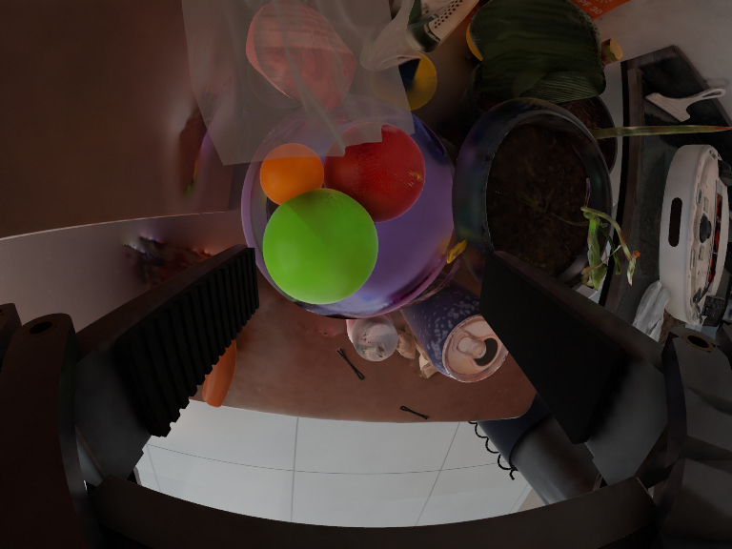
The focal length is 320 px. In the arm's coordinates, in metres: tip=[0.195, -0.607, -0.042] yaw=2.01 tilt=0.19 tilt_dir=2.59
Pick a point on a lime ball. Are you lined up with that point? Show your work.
Lime ball: at (325, 259)
Spot straight below the gripper: (351, 248)
Gap right in the image ≈ -0.015 m
Gap up in the image ≈ -0.005 m
Image right, in the arm's axes = (cos(yaw), sin(yaw)) = (cos(2.01), sin(2.01)) = (-0.425, 0.905)
Image up, in the arm's axes = (-sin(yaw), cos(yaw)) = (-0.905, -0.425)
Move = gap right · image right + gap up · image up = -0.015 · (-0.425, 0.905) + (-0.005) · (-0.905, -0.425) = (0.011, -0.011) m
Target = tip + move = (0.195, -0.607) + (0.011, -0.011) = (0.206, -0.618) m
Length of the move = √(0.011² + (-0.011)²) = 0.016 m
Lined up (within 0.02 m)? 0.016 < 0.02, so yes
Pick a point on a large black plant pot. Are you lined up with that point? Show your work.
Large black plant pot: at (559, 199)
Spot straight below the gripper: (351, 248)
Gap right in the image ≈ 0.190 m
Gap up in the image ≈ 0.041 m
Image right, in the arm's axes = (cos(yaw), sin(yaw)) = (cos(2.01), sin(2.01)) = (-0.425, 0.905)
Image up, in the arm's axes = (-sin(yaw), cos(yaw)) = (-0.905, -0.425)
Move = gap right · image right + gap up · image up = 0.190 · (-0.425, 0.905) + 0.041 · (-0.905, -0.425) = (-0.118, 0.155) m
Target = tip + move = (0.195, -0.607) + (-0.118, 0.155) = (0.077, -0.452) m
Length of the move = √((-0.118)² + 0.155²) = 0.195 m
Lined up (within 0.02 m)? 0.195 ≥ 0.02, so no
